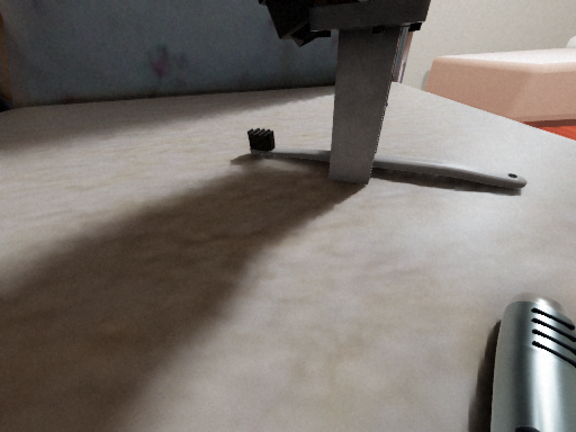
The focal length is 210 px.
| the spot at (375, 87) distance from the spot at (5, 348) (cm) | 16 |
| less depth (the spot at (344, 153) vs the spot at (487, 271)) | spot at (487, 271) |
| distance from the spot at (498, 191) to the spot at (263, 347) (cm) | 14 |
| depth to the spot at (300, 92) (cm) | 38 |
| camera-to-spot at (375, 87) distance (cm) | 10 |
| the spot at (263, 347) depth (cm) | 6 |
